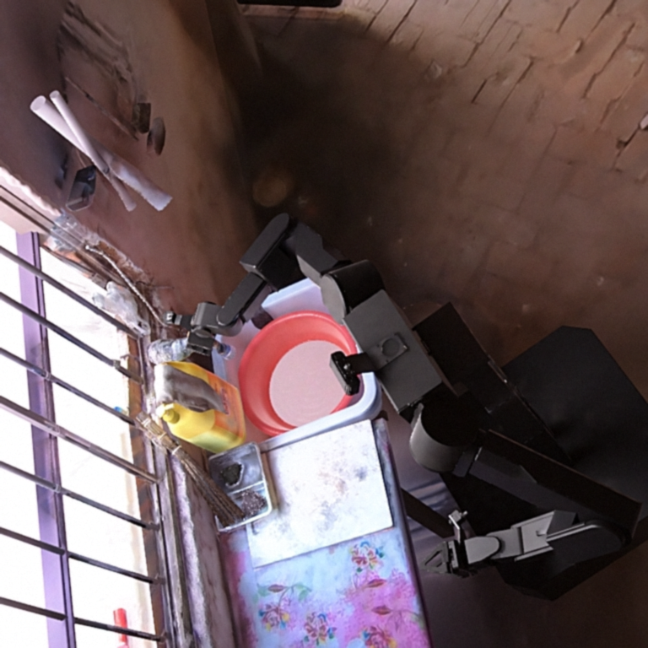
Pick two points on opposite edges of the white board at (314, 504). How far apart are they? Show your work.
Actual size ≈ 29.5 cm
Edges: (296, 442), (327, 546)
Size in the image = √((327 − 296)² + (546 − 442)²) = 109 px
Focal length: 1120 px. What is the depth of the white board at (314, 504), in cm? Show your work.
Depth = focal length × actual size ÷ size in the image = 1120 × 29.5 ÷ 109 = 303.1 cm
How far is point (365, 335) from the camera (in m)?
2.350
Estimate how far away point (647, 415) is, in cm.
309.6
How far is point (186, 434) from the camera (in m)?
2.870
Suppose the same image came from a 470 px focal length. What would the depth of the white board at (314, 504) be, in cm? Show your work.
Depth = focal length × actual size ÷ size in the image = 470 × 29.5 ÷ 109 = 127.2 cm
